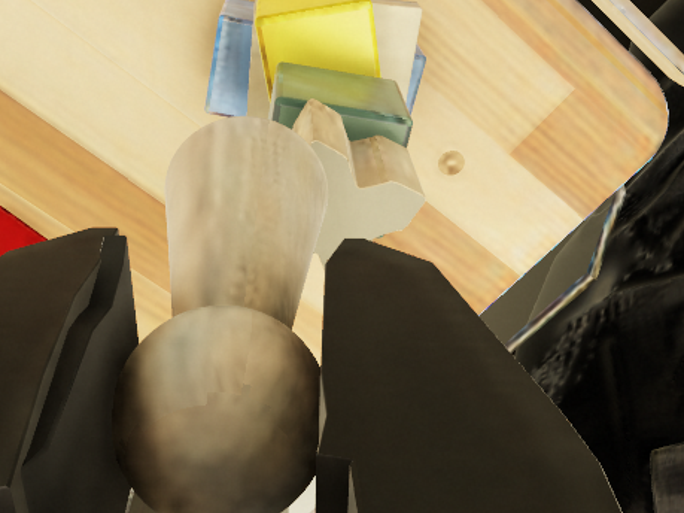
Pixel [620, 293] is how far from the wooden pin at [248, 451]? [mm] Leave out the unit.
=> 385
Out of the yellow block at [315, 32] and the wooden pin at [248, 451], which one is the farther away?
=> yellow block
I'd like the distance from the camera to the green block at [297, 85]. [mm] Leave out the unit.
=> 171
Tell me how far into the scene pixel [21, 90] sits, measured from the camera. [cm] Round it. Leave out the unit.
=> 25
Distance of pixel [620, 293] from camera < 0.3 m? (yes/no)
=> No
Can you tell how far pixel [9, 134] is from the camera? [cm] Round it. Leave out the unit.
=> 26
